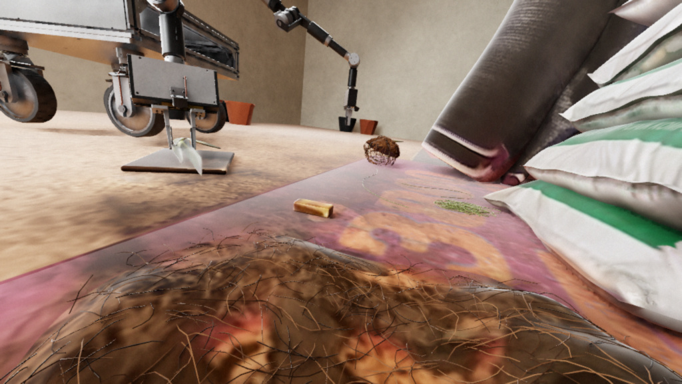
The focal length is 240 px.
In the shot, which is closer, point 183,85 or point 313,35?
point 183,85

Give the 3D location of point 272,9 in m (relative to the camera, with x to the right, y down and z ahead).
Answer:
(-0.313, -0.827, 1.102)

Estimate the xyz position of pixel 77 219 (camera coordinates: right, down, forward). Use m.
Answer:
(-0.274, 0.029, 0.252)

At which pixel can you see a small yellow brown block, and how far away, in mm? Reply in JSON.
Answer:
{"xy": [302, 205], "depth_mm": 334}

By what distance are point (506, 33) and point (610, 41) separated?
214mm

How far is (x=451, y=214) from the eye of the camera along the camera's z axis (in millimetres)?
407

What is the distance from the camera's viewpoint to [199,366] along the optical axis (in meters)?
0.11

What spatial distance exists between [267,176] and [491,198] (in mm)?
452

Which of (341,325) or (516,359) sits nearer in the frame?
(516,359)

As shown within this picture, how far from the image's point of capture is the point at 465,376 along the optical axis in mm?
125

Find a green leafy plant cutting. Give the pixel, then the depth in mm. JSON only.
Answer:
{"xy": [182, 146], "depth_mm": 516}

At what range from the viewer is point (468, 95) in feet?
2.29

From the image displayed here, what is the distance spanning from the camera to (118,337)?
0.12 m

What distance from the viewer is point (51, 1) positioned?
1.772 ft

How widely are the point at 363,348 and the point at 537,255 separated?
0.888 ft

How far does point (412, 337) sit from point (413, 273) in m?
0.08

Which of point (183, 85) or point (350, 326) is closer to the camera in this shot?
point (350, 326)

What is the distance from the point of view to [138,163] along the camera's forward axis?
1.480 ft

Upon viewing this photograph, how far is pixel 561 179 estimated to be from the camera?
33.4cm
